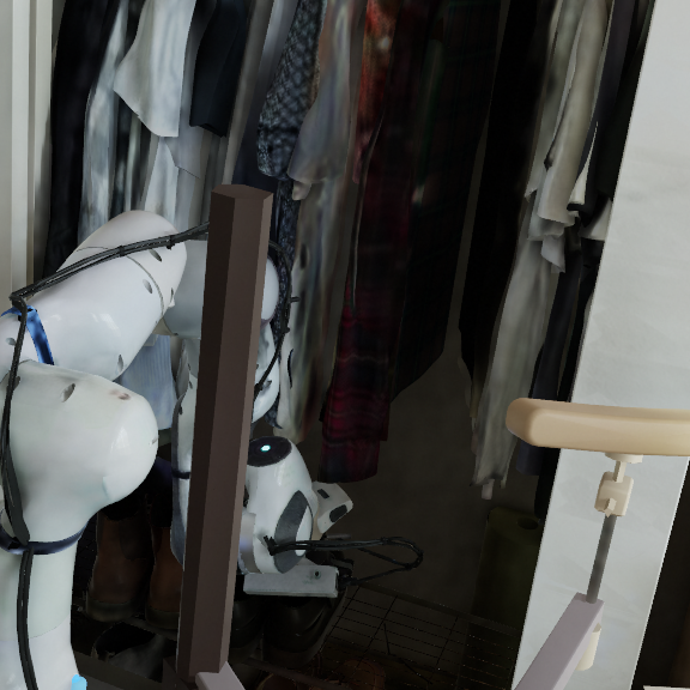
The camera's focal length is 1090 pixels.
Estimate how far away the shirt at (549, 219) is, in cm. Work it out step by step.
Actual size ≈ 64.0 cm
Edge pixels: (478, 486), (606, 8)
Apparent size = √((606 − 478)² + (486 − 8)²) = 495 px
Distance from the camera = focal length × actual size ÷ apparent size = 1090 × 64.0 ÷ 495 = 140.9 cm
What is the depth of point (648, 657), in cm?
200.9
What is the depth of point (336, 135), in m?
1.36
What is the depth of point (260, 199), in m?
0.53
